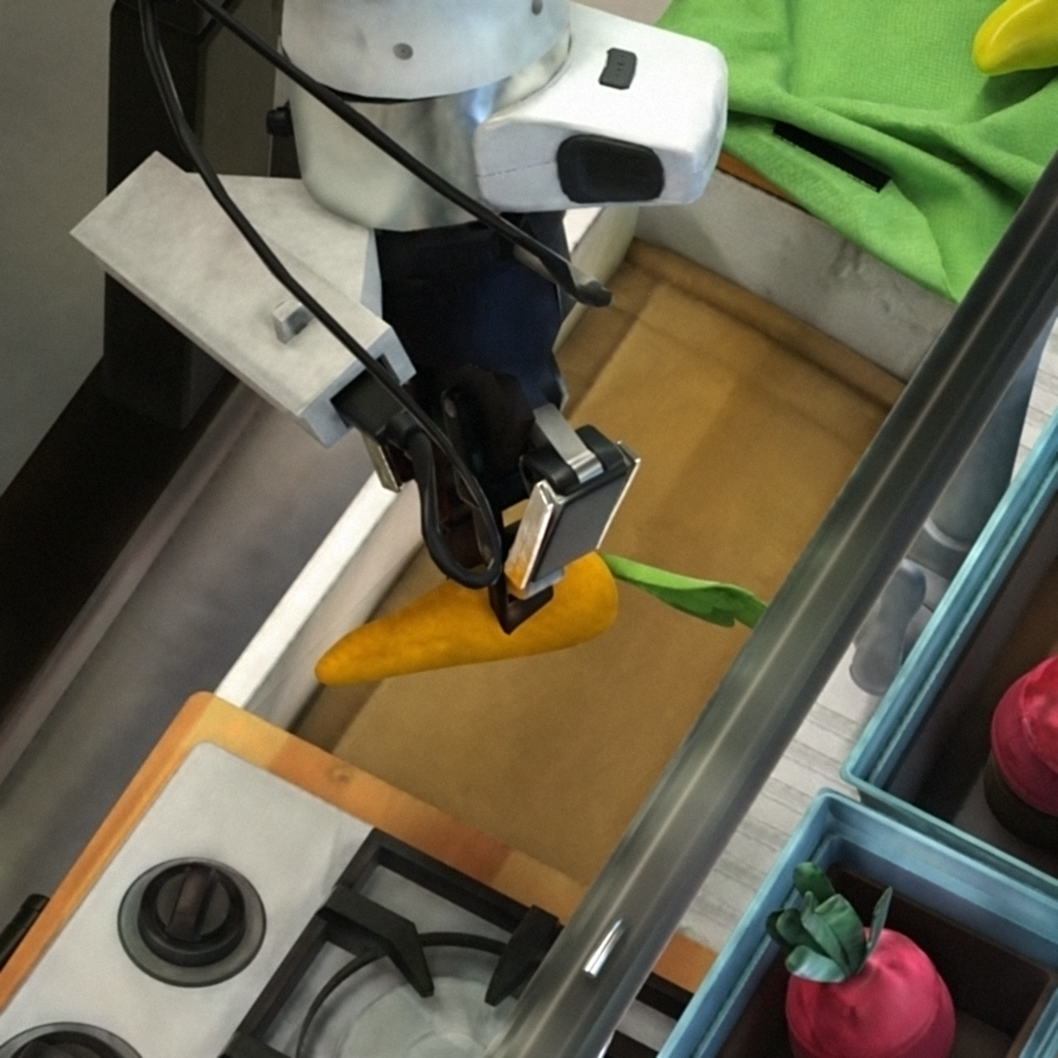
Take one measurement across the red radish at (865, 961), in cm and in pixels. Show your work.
Actual size ≈ 4.0 cm
Edges: (790, 978), (921, 950)
Size in the image = √((921 − 790)² + (978 − 950)²) = 134 px
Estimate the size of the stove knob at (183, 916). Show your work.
Actual size ≈ 3.7 cm
Edges: (137, 925), (245, 905)
Size in the image = √((245 − 137)² + (925 − 905)²) = 110 px
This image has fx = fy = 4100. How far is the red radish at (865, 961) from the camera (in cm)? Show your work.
Depth = focal length × actual size ÷ size in the image = 4100 × 4.0 ÷ 134 = 122.4 cm
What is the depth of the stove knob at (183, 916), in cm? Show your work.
Depth = focal length × actual size ÷ size in the image = 4100 × 3.7 ÷ 110 = 137.9 cm
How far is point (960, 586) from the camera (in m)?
1.303
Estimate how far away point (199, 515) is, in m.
2.193
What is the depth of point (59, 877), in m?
2.057
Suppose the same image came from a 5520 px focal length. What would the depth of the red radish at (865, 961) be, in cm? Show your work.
Depth = focal length × actual size ÷ size in the image = 5520 × 4.0 ÷ 134 = 164.8 cm
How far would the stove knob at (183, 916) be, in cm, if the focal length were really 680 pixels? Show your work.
Depth = focal length × actual size ÷ size in the image = 680 × 3.7 ÷ 110 = 22.9 cm
